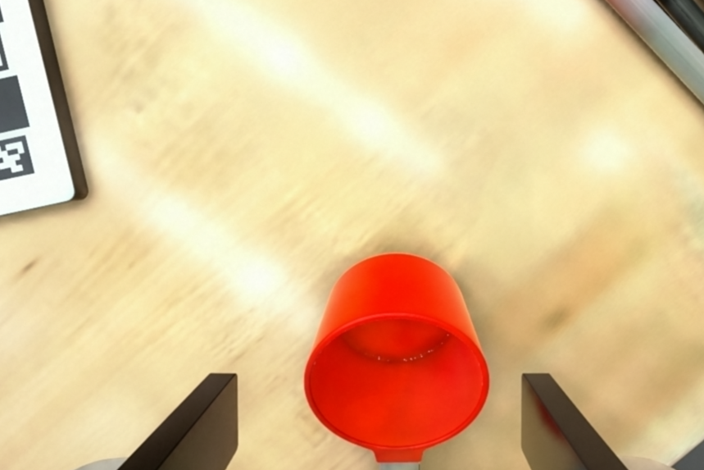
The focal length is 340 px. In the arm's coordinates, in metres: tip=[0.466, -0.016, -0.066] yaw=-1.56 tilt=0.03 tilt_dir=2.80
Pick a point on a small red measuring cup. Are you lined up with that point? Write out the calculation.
Small red measuring cup: pixel (420, 368)
Going straight down, the gripper lands at: (384, 339)
Error right in the picture ≈ 0.014 m
Error up in the picture ≈ -0.010 m
Picture right, in the arm's axes = (cos(yaw), sin(yaw)) = (cos(-1.56), sin(-1.56)) = (0.011, -1.000)
Picture up, in the arm's axes = (-sin(yaw), cos(yaw)) = (1.000, 0.011)
Move = error right · picture right + error up · picture up = 0.014 · (0.011, -1.000) + (-0.010) · (1.000, 0.011) = (-0.010, -0.014) m
Target = tip + move = (0.466, -0.016) + (-0.010, -0.014) = (0.456, -0.030) m
Distance to move = √((-0.010)² + (-0.014)²) = 0.017 m
Lined up (within 0.02 m)? 0.017 < 0.02, so yes
